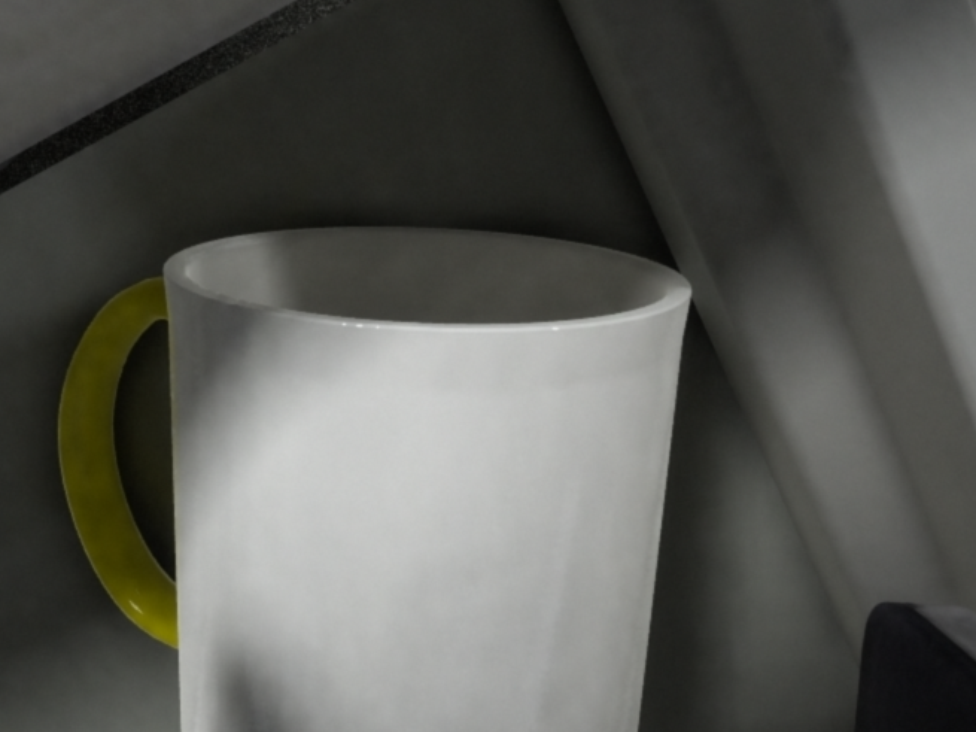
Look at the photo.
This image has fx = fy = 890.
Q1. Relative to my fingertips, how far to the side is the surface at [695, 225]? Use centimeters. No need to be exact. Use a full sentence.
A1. Laterally, the surface at [695, 225] lies away from the gripper tips by 6 centimeters to the right.

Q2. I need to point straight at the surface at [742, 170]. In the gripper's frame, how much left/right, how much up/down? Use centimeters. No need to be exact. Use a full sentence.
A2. The alignment correction needed for the surface at [742, 170] in the gripper's own frame is 6 centimeters to the right and 4 centimeters up.

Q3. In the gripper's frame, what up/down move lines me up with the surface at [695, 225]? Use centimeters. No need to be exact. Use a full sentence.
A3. For the arm to point straight at the surface at [695, 225], its up/down shift in the gripper's own frame is 4 centimeters up.

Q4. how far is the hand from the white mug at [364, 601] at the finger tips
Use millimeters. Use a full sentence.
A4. The straight-line distance between the gripper tips and the white mug at [364, 601] is 29 millimeters.

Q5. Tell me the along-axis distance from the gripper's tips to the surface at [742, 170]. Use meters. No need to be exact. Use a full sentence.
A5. Along the gripper's pointing direction, the surface at [742, 170] lies ahead of the fingertips by 0.07 meters.

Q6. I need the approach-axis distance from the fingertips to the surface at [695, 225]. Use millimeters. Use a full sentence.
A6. Projected onto the approach axis, the distance from the fingertips to the surface at [695, 225] comes to 83 millimeters.

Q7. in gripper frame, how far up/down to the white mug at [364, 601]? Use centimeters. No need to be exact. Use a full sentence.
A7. The gripper's vertical error to the white mug at [364, 601], expressed in its own frame, is 1 centimeter down.

